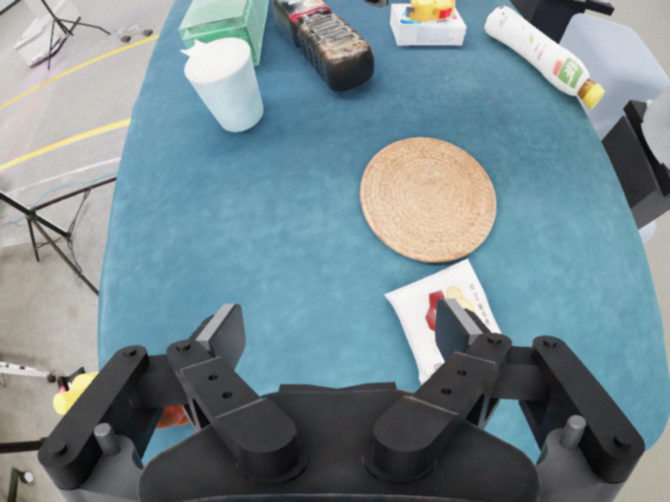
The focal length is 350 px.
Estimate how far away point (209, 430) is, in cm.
6.8
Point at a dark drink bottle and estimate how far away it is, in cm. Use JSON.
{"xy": [338, 52], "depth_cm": 37.5}
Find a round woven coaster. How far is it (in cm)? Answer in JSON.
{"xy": [412, 188], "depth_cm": 37.3}
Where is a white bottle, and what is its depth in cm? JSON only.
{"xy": [518, 31], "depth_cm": 40.9}
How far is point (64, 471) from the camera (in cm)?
4.8
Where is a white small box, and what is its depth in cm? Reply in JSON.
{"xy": [399, 20], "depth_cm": 42.7}
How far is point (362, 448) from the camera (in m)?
0.063
